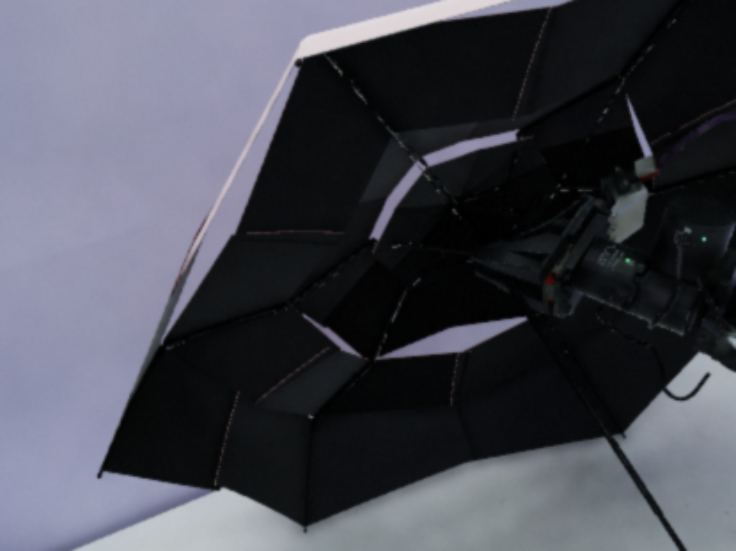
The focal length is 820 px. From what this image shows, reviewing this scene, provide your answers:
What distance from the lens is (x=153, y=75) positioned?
0.786 meters

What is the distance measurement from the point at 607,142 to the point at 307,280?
0.331 meters

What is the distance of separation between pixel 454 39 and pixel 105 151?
0.368m

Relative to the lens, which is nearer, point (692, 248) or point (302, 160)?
point (302, 160)

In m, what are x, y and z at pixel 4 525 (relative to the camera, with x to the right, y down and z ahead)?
(-0.428, 0.294, 0.929)

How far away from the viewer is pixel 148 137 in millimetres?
810

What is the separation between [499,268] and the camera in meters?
0.804

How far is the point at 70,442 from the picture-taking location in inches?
36.35

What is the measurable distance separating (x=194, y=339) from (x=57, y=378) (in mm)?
215

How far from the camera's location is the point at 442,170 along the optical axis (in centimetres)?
79.7

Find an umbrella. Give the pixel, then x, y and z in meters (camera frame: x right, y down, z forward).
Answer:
(368,107), at (-0.001, -0.130, 0.653)

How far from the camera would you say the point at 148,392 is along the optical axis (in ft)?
2.448

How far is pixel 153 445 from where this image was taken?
750mm

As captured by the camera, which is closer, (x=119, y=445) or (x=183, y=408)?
(x=119, y=445)

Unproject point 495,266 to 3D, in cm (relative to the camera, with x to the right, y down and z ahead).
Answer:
(12.3, -0.7, 80.6)

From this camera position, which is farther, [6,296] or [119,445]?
[6,296]

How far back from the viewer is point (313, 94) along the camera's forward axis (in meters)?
0.617

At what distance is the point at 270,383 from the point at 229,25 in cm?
36.2
